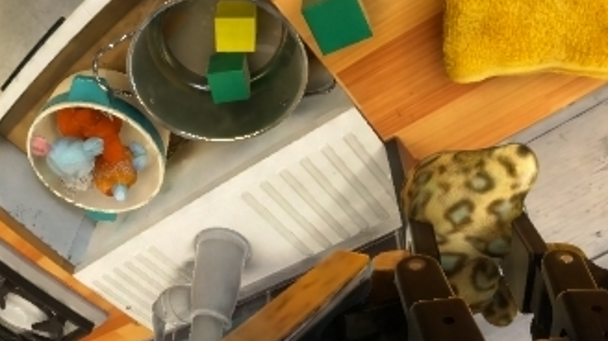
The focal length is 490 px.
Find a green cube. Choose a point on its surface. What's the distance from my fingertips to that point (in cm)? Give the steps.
Where the fingertips would meet: pixel (463, 226), depth ≈ 16.7 cm
Green cube: pixel (343, 19), depth ≈ 24.5 cm
Forward = object depth - fingertip depth = 24.5 - 16.7 = 7.8 cm
Right of the fingertips ≈ -4.3 cm
Down from the fingertips ≈ -9.7 cm
Straight-line distance = sqrt(forward^2 + right^2 + down^2) = sqrt(7.8^2 + (-4.3)^2 + (-9.7)^2) = 13.2 cm
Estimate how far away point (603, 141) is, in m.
0.284
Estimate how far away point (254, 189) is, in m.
0.354
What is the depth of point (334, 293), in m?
0.107
